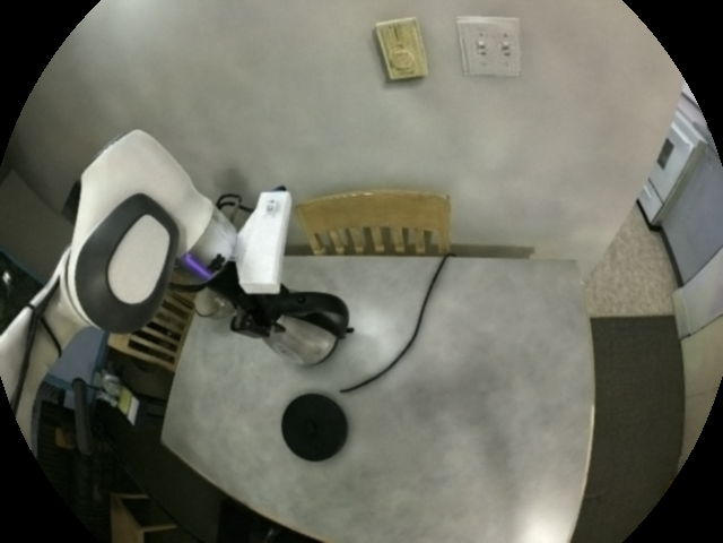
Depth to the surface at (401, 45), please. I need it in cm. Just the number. 32.0
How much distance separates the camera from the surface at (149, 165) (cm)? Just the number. 15.5
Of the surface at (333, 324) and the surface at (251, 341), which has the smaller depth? surface at (333, 324)
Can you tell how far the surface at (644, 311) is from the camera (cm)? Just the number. 87.6
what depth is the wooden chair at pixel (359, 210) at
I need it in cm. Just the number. 67.2
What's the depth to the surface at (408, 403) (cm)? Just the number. 48.7
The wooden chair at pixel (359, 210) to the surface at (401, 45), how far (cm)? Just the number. 42.3
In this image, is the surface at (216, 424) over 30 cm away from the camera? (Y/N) Y
